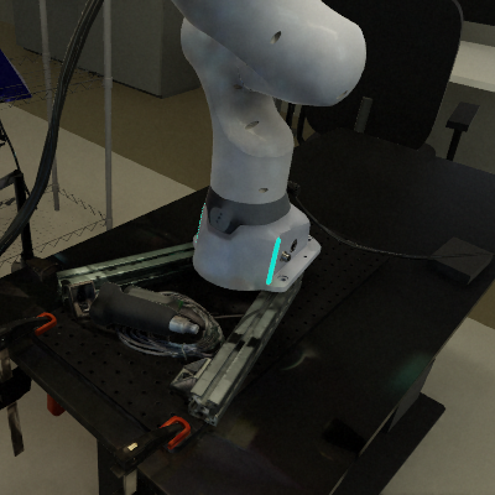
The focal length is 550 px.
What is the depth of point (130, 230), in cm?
106.6
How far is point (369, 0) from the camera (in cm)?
171.7
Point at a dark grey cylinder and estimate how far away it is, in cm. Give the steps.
Location: (116, 306)
Opposite edges: (142, 330), (148, 290)
Apparent size = √((148 − 142)² + (330 − 290)²) = 40 px
Actual size ≈ 6.0 cm
Depth = focal length × actual size / apparent size = 550 × 6.0 / 40 = 82.5 cm
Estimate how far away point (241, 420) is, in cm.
69.4
